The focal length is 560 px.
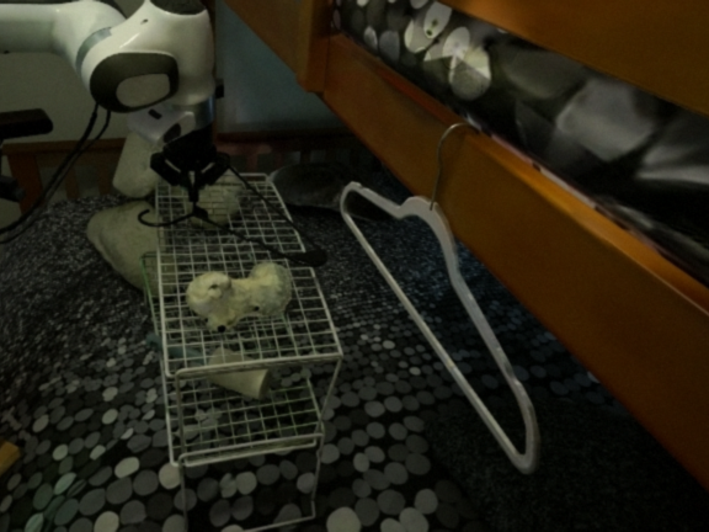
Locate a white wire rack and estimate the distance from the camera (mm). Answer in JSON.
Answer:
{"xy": [177, 394], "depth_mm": 730}

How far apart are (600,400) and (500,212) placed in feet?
3.238

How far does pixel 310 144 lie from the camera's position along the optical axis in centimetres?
200.1

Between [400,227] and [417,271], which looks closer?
[417,271]

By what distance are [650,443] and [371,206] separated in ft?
3.520

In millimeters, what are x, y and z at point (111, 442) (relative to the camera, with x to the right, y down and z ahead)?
(-455, 330, 1014)

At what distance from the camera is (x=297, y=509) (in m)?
0.975

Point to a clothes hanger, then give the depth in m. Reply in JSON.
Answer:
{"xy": [438, 222], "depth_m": 0.555}

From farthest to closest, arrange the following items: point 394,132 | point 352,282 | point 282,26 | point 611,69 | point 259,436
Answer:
point 352,282, point 259,436, point 282,26, point 394,132, point 611,69

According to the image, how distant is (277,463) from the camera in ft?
3.383

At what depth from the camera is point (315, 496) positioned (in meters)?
1.001

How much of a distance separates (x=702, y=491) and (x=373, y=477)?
537mm

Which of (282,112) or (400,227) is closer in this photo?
(400,227)

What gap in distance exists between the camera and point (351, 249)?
166.4 centimetres

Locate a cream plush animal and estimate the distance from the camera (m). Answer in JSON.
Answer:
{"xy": [260, 299], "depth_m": 0.794}

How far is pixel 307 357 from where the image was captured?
765 millimetres

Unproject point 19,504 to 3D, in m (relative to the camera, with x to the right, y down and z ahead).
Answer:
(-0.596, 0.423, 0.953)

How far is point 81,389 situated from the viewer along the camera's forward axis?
1116 mm

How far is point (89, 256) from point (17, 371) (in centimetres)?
40.0

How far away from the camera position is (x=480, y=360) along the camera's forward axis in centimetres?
134.7
